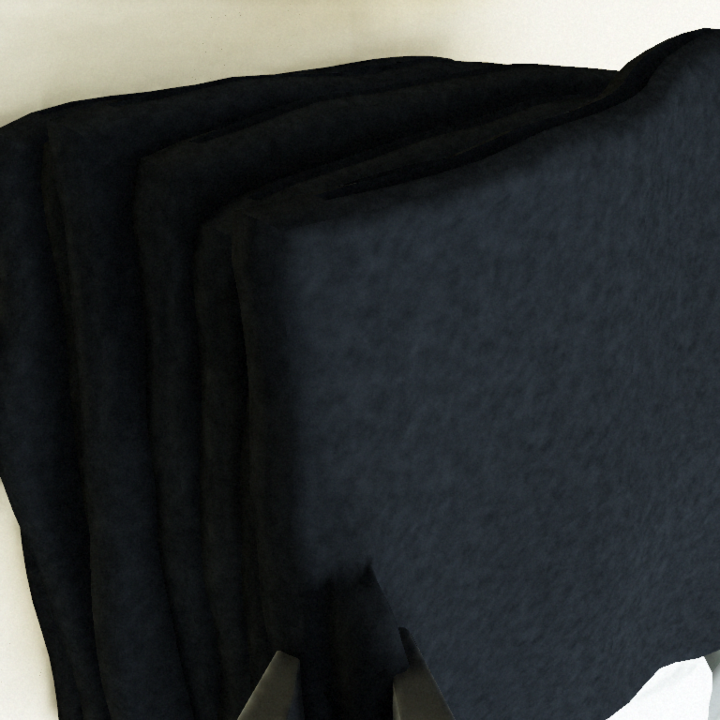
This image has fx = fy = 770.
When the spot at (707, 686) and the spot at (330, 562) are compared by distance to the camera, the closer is the spot at (330, 562).
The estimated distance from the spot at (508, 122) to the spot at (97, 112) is 3.1 in.
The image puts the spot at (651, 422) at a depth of 6.5 in.
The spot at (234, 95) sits 5.3 in from the camera.
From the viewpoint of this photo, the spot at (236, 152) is 4.9 in away.
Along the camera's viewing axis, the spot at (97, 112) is 4.9 in out.
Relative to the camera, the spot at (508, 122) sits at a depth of 6.0 in.
